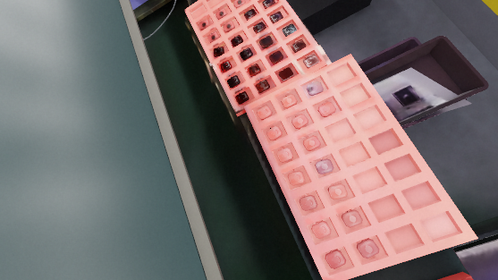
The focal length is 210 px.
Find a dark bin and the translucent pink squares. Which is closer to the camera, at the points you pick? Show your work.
Dark bin: at (423, 72), depth ≈ 97.0 cm
Translucent pink squares: at (366, 247), depth ≈ 49.7 cm
Comparison: 49.7 < 97.0
Closer: translucent pink squares
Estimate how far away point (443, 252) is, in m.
0.512
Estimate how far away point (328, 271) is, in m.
0.516
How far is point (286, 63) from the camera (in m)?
0.690
